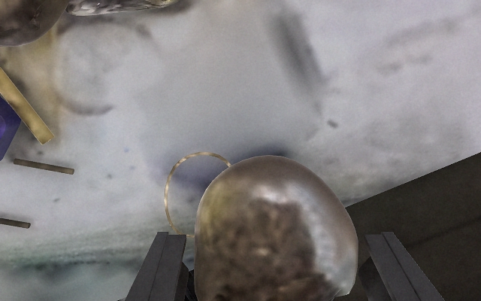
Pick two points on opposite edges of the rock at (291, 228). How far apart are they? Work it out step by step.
True span ≈ 6.4 cm
Opposite edges: (194, 228), (354, 228)
Span in pixels = 354 − 194 = 160 px
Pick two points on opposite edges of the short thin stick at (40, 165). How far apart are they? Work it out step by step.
True span ≈ 2.8 cm
Opposite edges: (13, 161), (74, 171)
Span in pixels = √((74 − 13)² + (171 − 161)²) = 62 px
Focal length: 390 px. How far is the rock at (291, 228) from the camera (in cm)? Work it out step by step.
Distance = focal length × true span / span in pixels = 390 × 6.4 / 160 = 15.6 cm
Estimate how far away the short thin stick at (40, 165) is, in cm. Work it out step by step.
Distance = focal length × true span / span in pixels = 390 × 2.8 / 62 = 17.6 cm
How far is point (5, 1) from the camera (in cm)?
13.8
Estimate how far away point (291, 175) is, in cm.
14.6
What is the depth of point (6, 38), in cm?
14.4
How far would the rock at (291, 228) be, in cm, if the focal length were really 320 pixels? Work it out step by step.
Distance = focal length × true span / span in pixels = 320 × 6.4 / 160 = 12.8 cm
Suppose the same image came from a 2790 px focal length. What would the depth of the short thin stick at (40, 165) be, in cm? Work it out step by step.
Distance = focal length × true span / span in pixels = 2790 × 2.8 / 62 = 126.0 cm
